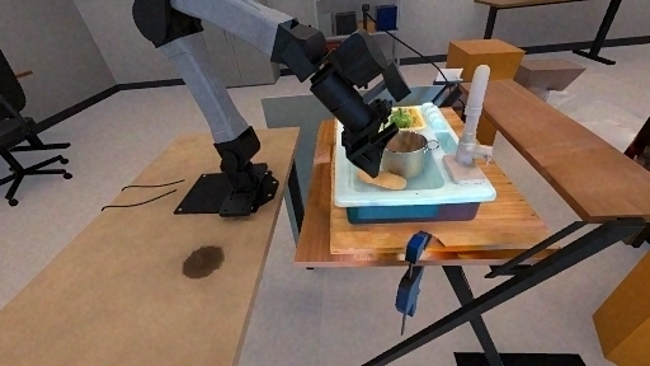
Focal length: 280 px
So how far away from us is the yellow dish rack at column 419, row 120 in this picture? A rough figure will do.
approximately 67 cm
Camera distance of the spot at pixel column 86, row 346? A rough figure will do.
approximately 42 cm
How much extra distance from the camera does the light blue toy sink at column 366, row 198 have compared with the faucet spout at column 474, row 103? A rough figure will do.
approximately 9 cm
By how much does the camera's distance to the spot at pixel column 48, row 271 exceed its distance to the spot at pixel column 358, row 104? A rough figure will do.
approximately 8 cm
